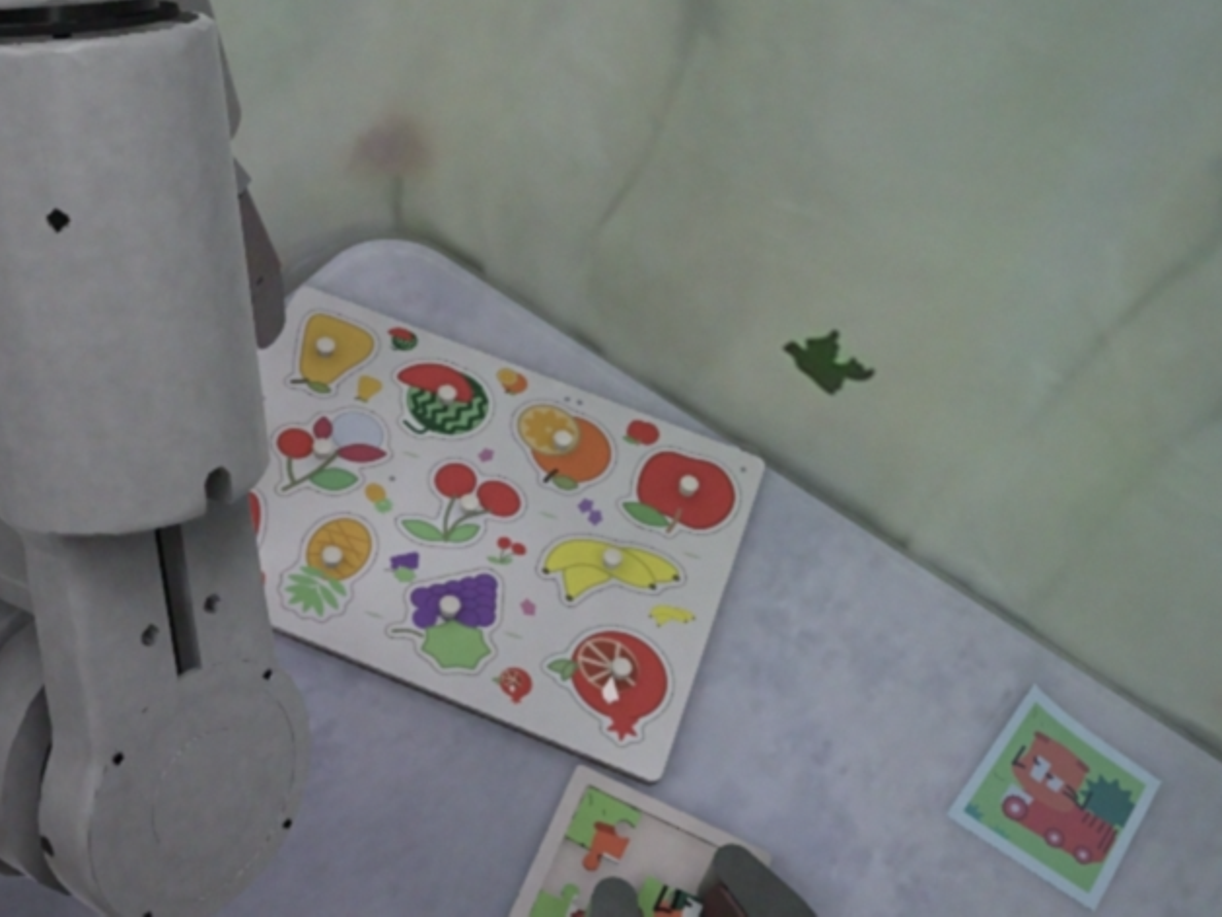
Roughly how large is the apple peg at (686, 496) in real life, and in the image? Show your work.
Physical span ≈ 6.3 cm
Edge pixels: (632, 477), (735, 514)
Span in the image = √((735 − 632)² + (514 − 477)²) = 109 px
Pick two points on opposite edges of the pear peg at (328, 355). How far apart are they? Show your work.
Physical span ≈ 4.2 cm
Edge pixels: (295, 344), (363, 367)
Span in the image = √((363 − 295)² + (367 − 344)²) = 72 px
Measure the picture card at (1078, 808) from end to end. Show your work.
Physical span ≈ 8.5 cm
Edge pixels: (990, 749), (1129, 842)
Span in the image = √((1129 − 990)² + (842 − 749)²) = 167 px
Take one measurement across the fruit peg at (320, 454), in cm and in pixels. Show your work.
Physical span ≈ 6.2 cm
Edge pixels: (280, 461), (388, 443)
Span in the image = √((388 − 280)² + (461 − 443)²) = 109 px
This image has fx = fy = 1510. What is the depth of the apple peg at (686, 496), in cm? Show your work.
Distance from the camera = focal length × physical span ÷ span in the image = 1510 × 6.3 ÷ 109 = 87.3 cm
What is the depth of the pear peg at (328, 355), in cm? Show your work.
Distance from the camera = focal length × physical span ÷ span in the image = 1510 × 4.2 ÷ 72 = 88.1 cm
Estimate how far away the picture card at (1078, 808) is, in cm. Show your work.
Distance from the camera = focal length × physical span ÷ span in the image = 1510 × 8.5 ÷ 167 = 76.9 cm
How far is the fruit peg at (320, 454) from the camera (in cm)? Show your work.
Distance from the camera = focal length × physical span ÷ span in the image = 1510 × 6.2 ÷ 109 = 85.9 cm
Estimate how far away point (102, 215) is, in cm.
34.5
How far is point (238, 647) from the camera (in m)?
0.433
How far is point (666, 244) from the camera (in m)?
0.860
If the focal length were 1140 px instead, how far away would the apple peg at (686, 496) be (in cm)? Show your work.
Distance from the camera = focal length × physical span ÷ span in the image = 1140 × 6.3 ÷ 109 = 65.9 cm
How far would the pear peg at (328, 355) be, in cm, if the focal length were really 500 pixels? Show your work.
Distance from the camera = focal length × physical span ÷ span in the image = 500 × 4.2 ÷ 72 = 29.2 cm
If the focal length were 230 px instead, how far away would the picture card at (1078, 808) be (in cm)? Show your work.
Distance from the camera = focal length × physical span ÷ span in the image = 230 × 8.5 ÷ 167 = 11.7 cm
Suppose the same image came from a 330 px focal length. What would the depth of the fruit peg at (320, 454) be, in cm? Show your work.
Distance from the camera = focal length × physical span ÷ span in the image = 330 × 6.2 ÷ 109 = 18.8 cm
